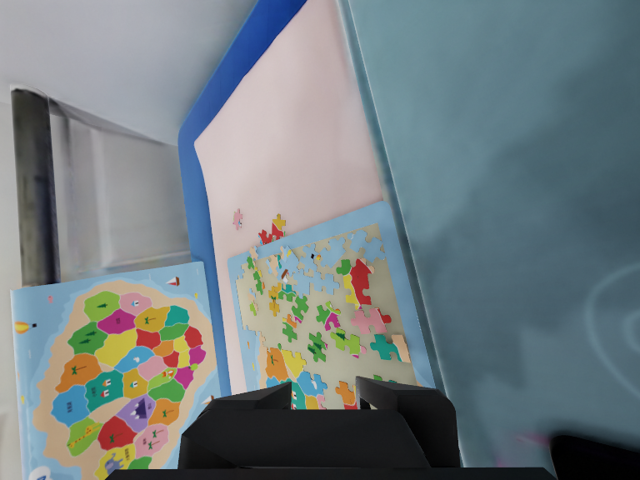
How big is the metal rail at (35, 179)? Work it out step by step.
Actual size ≈ 33.5 cm
Endpoints: (30, 85), (41, 285)
Size in pixels = sqrt((41 - 30)^2 + (285 - 85)^2) = 200 px
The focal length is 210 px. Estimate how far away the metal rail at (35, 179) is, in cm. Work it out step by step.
Distance = focal length * actual size / size in pixels = 210 * 33.5 / 200 = 35.2 cm
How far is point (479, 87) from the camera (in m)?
0.117
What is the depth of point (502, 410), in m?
0.121
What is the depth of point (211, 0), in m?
0.275
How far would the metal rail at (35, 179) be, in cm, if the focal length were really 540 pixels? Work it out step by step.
Distance = focal length * actual size / size in pixels = 540 * 33.5 / 200 = 90.5 cm
